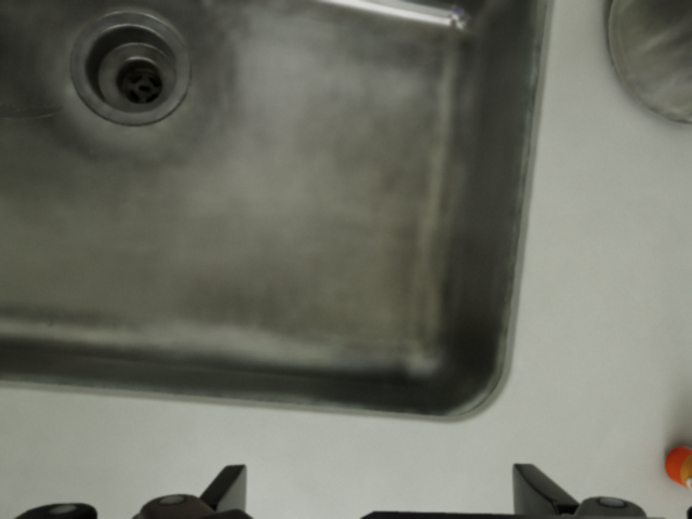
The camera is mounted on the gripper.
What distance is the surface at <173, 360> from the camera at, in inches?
~18.9 inches
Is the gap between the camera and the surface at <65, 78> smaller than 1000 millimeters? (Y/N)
Y
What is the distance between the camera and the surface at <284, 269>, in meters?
~0.528 meters
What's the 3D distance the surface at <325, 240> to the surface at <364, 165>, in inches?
~3.5 inches
